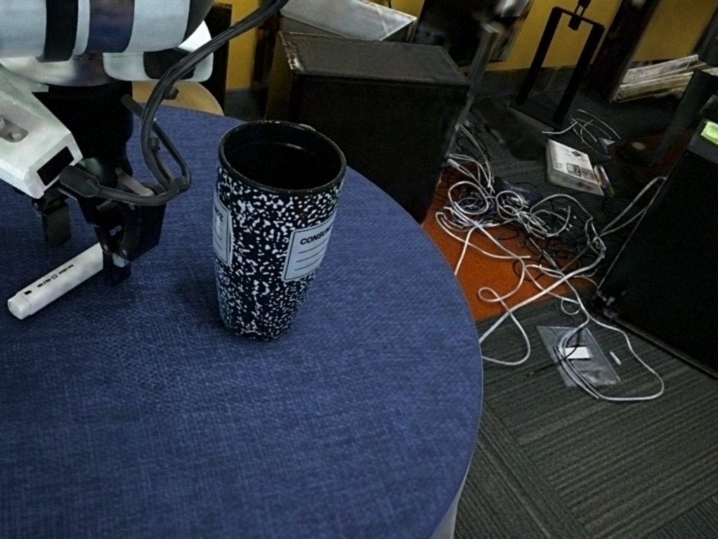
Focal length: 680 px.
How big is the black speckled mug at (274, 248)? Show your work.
Actual size ≈ 16.9 cm
Endpoints: (267, 340), (284, 121)
Apparent size = sqrt((284 - 267)^2 + (340 - 121)^2) = 220 px
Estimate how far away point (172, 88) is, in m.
0.395
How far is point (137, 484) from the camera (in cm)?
43.0
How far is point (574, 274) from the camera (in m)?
1.902
